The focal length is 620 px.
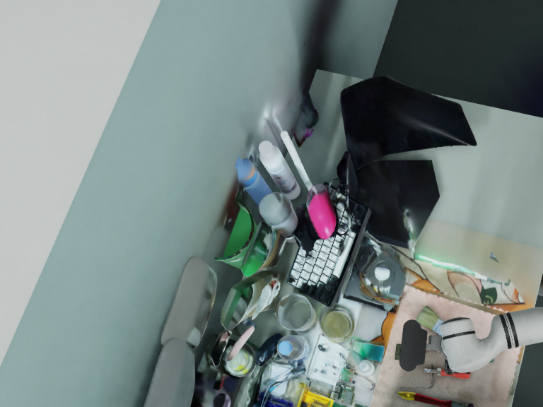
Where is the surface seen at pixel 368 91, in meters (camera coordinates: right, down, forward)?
(0.238, -0.276, 1.507)

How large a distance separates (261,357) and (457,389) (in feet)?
1.534

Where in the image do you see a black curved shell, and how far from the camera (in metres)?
[388, 114], 1.524 metres

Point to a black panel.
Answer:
[415, 187]

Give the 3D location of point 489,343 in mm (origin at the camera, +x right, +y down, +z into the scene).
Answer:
(361, 232, 1003)

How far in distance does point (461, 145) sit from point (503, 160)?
11.2cm

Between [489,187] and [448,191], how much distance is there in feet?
0.338

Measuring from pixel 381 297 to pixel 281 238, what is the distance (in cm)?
28.6

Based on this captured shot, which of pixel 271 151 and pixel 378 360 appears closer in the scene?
pixel 271 151

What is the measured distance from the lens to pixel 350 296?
5.007 feet

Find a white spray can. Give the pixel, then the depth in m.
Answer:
(283,181), 1.523 m

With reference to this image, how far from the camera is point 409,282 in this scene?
151.9cm

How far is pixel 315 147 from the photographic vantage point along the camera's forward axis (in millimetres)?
1685

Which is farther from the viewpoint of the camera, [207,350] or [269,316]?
[269,316]

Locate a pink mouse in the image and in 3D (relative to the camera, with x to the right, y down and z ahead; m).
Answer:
(316, 223), at (0.110, 0.049, 1.497)

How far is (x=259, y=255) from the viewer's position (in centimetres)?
139.8

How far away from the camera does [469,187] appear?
1.559 meters

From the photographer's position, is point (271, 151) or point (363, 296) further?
point (363, 296)

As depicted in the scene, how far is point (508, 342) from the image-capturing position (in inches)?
39.16

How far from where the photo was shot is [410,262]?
5.030ft

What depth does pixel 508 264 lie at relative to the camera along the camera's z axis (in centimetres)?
147.9
